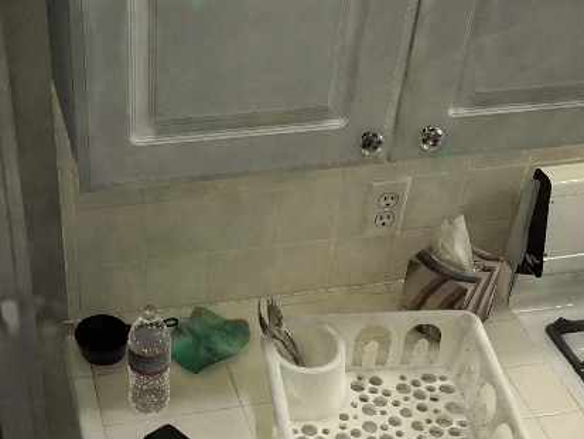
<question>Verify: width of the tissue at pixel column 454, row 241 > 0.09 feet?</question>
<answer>Yes.</answer>
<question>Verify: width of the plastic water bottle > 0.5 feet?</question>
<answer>No.</answer>
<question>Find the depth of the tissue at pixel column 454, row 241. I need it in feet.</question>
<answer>I'd estimate 4.9 feet.</answer>
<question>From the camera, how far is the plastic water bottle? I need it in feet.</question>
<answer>The depth is 4.4 feet.</answer>
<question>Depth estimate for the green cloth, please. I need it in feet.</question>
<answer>It's about 5.1 feet away.</answer>
